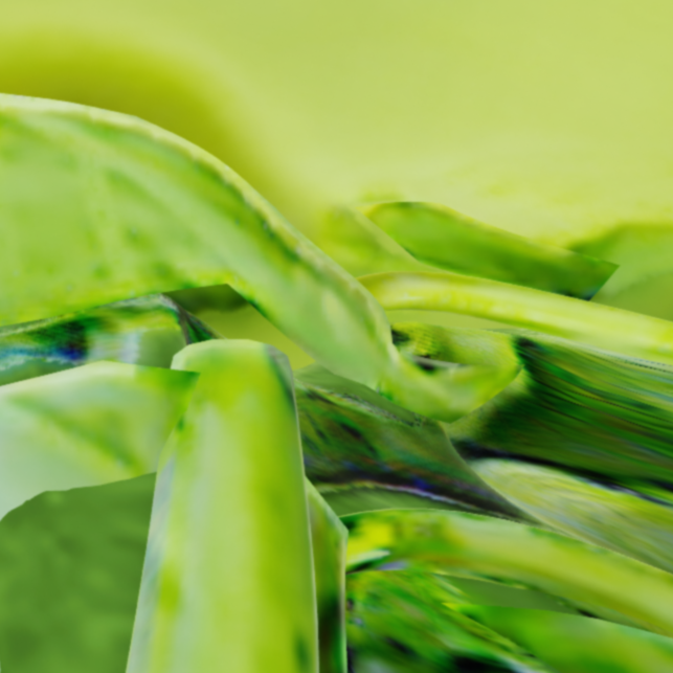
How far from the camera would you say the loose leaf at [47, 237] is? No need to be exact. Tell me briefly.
Maybe 13 centimeters.
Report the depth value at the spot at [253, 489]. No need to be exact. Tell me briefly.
Depth: 10 centimeters.
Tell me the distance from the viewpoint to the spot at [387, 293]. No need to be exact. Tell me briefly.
The camera is 19 centimeters from the spot at [387, 293].
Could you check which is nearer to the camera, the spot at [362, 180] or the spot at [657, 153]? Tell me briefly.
the spot at [657, 153]
